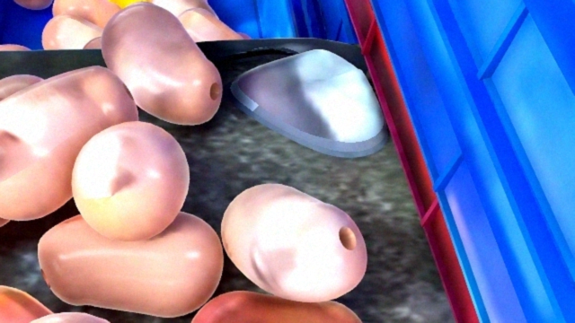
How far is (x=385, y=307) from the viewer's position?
443 millimetres

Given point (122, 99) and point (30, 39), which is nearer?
point (122, 99)

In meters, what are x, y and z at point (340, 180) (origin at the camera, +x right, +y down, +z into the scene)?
(0.043, 0.016, 0.503)

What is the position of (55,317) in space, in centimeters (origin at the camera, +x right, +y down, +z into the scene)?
(-10.2, 6.8, 27.1)

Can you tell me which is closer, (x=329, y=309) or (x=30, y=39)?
(x=329, y=309)

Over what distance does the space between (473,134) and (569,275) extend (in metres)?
0.082

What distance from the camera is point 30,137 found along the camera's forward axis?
0.345 meters

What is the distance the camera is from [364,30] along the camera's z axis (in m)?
0.572

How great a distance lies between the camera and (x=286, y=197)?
0.375 metres

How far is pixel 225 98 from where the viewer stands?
53.6 centimetres

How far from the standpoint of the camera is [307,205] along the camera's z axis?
0.356m

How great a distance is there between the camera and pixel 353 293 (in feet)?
1.462

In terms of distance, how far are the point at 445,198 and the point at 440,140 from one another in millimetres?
36

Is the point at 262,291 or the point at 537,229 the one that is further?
the point at 262,291

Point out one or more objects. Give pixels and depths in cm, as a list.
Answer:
- crate [440,87]: 33.8 cm

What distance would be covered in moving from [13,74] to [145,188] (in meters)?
0.244

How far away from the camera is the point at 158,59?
1.525 feet

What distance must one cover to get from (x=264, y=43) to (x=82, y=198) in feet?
0.879
